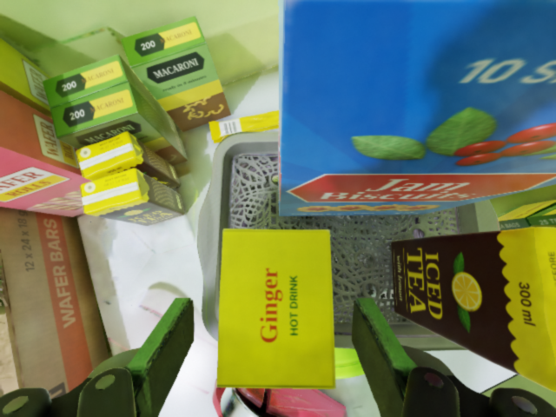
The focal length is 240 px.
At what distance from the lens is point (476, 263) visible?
0.410ft

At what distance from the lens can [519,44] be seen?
0.116 feet

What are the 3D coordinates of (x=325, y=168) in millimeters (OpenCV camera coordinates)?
(18, -15, 90)

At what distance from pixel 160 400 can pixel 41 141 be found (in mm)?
299

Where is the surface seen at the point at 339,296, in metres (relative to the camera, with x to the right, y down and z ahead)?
(0.054, 0.078, 0.214)

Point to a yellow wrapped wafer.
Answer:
(268, 119)

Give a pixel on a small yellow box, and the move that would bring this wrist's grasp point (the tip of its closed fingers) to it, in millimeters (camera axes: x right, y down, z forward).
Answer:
(270, 330), offset (-1, 2, -19)

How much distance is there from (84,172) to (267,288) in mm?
281

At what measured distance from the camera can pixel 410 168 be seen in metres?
0.09

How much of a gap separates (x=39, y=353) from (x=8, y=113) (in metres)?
0.26

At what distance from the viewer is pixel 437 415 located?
0.06 m

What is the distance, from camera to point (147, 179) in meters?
0.29

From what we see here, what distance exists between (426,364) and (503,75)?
8.2 cm

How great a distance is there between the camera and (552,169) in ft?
0.31

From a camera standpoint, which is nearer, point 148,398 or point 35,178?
point 148,398

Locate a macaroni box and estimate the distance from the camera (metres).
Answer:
(185, 79), 0.311 metres

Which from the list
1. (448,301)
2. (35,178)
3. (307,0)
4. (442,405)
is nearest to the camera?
(307,0)

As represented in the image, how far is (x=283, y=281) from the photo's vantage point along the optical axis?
10.6cm

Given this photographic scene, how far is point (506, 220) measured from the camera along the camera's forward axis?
0.953ft

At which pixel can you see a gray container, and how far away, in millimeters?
[214, 226], 211 millimeters

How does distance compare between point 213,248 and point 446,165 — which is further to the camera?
point 213,248
